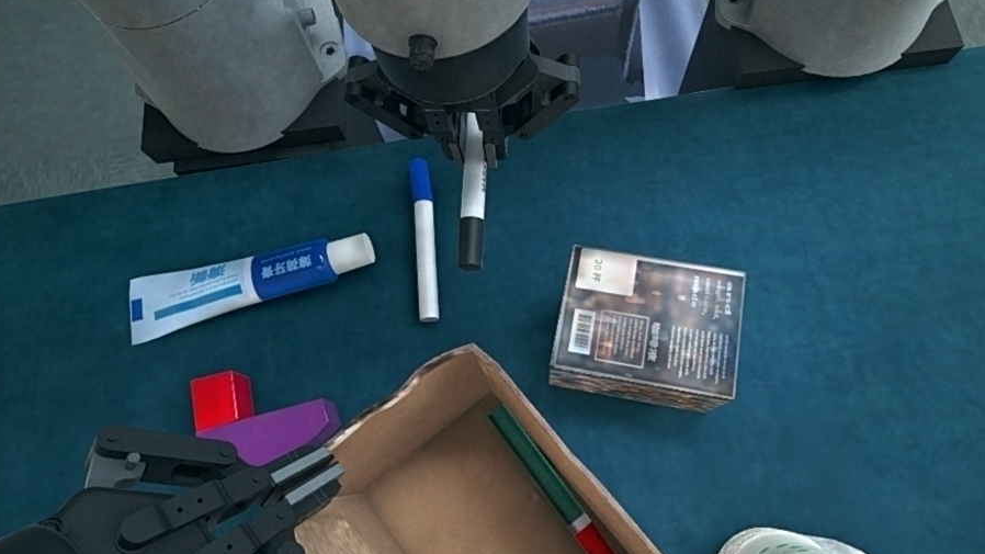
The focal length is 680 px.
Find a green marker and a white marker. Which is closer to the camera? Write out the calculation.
Green marker: at (562, 506), depth ≈ 45.9 cm
White marker: at (427, 260), depth ≈ 52.5 cm
Compare the depths: 45.9 < 52.5
Closer to the camera: green marker
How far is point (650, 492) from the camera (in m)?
0.473
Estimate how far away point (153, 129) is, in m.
0.575
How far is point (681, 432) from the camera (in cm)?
48.3
